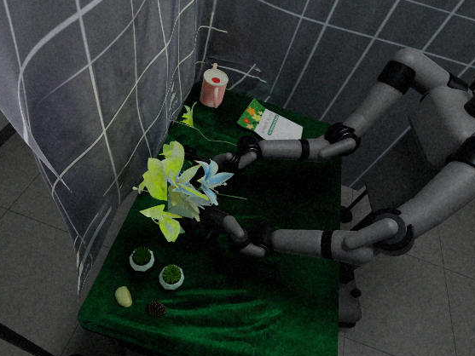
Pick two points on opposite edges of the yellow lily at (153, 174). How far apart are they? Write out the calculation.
Actual span ≈ 8.8 cm
Opposite edges: (150, 158), (158, 199)
Span in the image = sqrt((158 - 150)^2 + (199 - 158)^2) = 42 px
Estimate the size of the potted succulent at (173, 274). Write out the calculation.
Actual span ≈ 6.2 cm
Opposite edges: (162, 286), (180, 268)
Span in the image = sqrt((180 - 162)^2 + (286 - 268)^2) = 25 px
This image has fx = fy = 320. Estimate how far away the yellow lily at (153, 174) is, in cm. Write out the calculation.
Depth = focal length * actual span / span in the image = 320 * 8.8 / 42 = 67.0 cm
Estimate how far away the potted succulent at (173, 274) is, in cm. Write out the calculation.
Depth = focal length * actual span / span in the image = 320 * 6.2 / 25 = 79.4 cm
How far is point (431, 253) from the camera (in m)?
2.004
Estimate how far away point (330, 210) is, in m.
1.114
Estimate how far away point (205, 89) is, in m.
1.241
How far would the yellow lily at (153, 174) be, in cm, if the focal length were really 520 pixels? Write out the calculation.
Depth = focal length * actual span / span in the image = 520 * 8.8 / 42 = 109.0 cm
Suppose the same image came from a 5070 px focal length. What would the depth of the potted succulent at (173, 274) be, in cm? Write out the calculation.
Depth = focal length * actual span / span in the image = 5070 * 6.2 / 25 = 1257.4 cm
